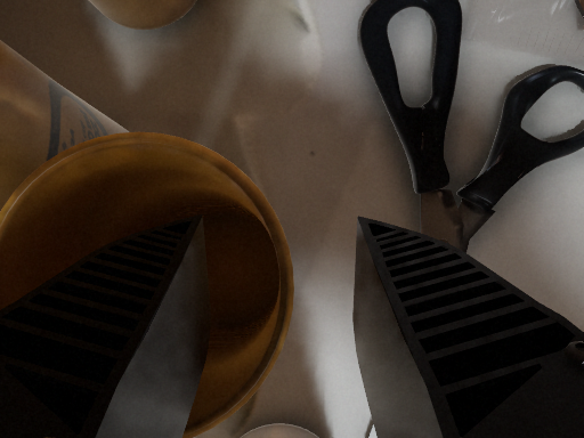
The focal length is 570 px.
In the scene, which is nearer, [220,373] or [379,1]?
[220,373]

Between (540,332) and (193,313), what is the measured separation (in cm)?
5.4

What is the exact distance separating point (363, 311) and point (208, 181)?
0.071 metres

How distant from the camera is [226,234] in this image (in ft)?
0.816

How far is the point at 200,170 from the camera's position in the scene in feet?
0.455

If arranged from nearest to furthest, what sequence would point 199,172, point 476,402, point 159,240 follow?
point 476,402 → point 159,240 → point 199,172

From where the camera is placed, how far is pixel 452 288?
0.082 m

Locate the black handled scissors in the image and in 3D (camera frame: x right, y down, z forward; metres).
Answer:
(484,191), at (0.082, -0.012, 0.243)

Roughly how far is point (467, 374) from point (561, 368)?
0.011m

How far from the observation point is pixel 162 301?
78 mm

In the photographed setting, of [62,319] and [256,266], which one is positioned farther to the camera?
[256,266]

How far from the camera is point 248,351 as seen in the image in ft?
0.520

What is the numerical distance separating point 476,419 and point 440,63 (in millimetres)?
207

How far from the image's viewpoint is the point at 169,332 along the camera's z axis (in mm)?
82

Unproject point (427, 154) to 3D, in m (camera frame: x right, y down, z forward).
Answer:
(0.058, -0.028, 0.244)

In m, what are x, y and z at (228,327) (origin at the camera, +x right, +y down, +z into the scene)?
(-0.027, 0.047, 0.245)

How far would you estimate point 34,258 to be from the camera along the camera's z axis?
134 millimetres

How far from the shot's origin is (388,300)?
0.260ft
